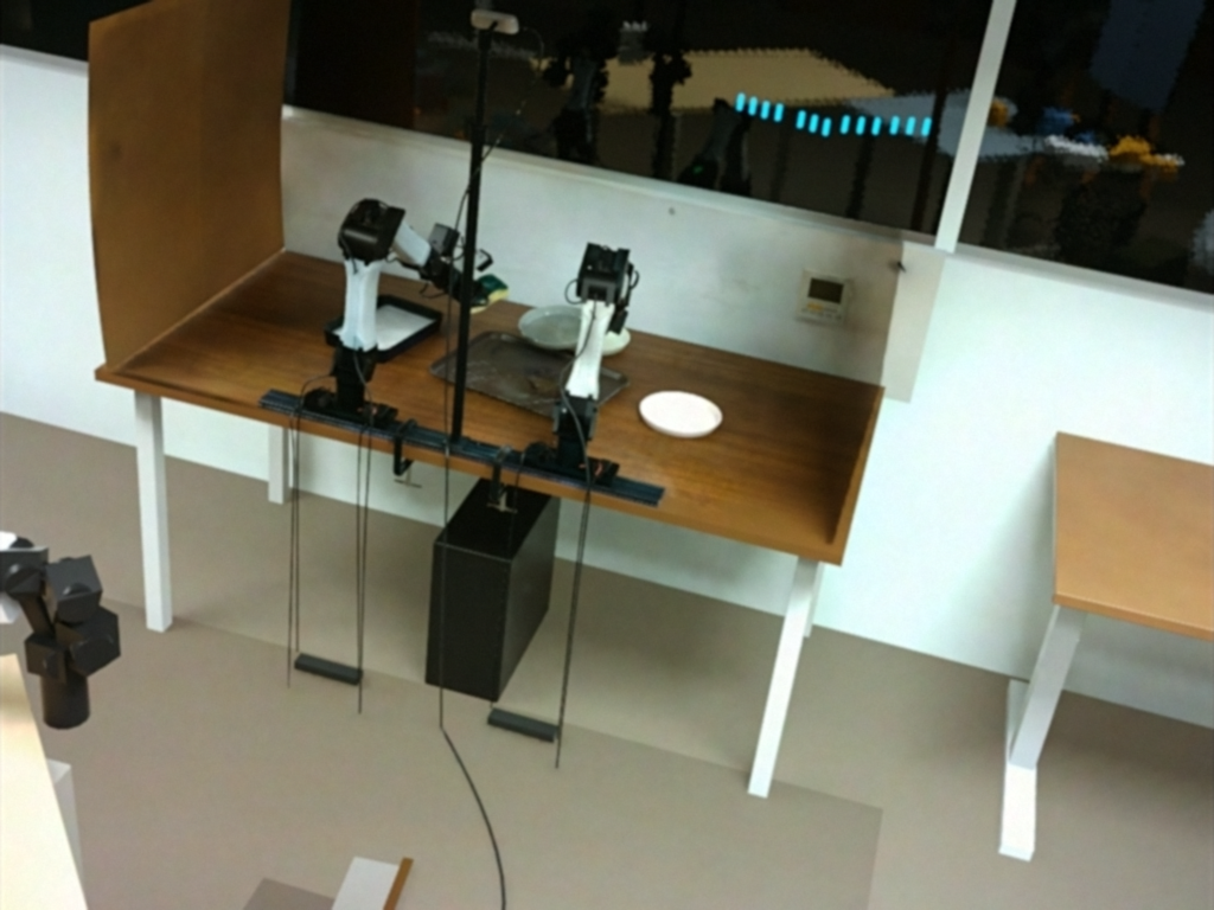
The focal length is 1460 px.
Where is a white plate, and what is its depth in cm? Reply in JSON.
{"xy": [669, 405], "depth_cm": 336.5}
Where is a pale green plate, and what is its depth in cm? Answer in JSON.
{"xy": [544, 324], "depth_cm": 350.2}
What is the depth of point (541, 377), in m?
3.42
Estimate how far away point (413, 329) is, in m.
3.54
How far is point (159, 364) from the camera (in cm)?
327.3
